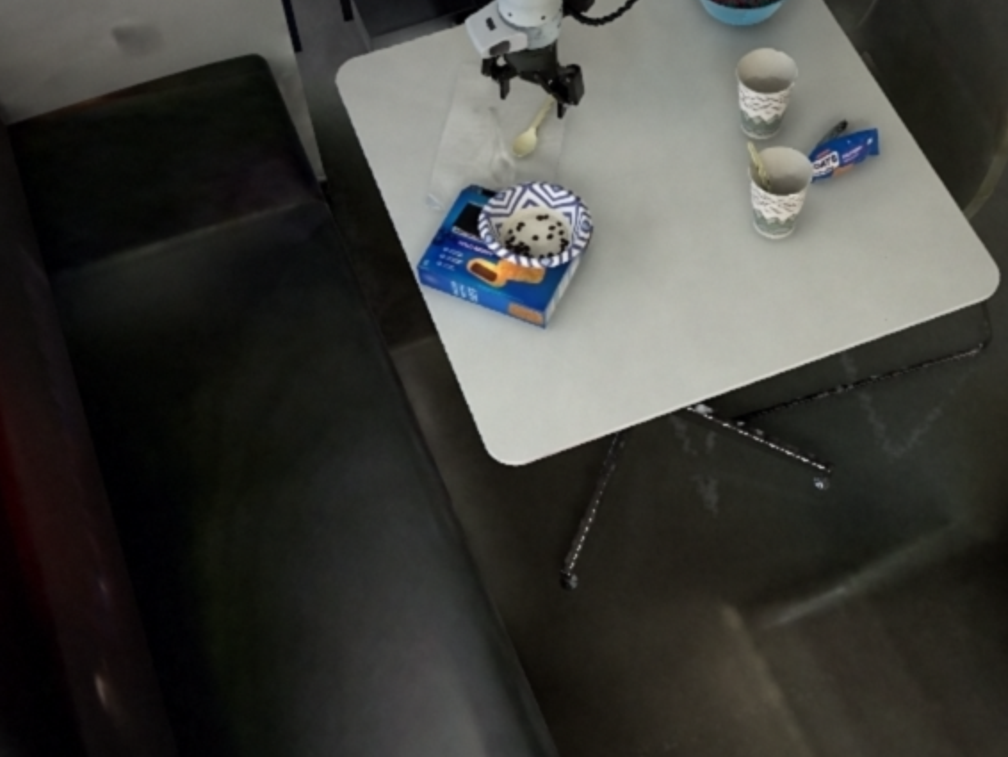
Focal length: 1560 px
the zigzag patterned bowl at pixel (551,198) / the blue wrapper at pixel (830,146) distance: 0.41 m
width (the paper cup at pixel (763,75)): 0.07 m
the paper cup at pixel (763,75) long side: 0.13 m
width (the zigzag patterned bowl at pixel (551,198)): 0.15 m
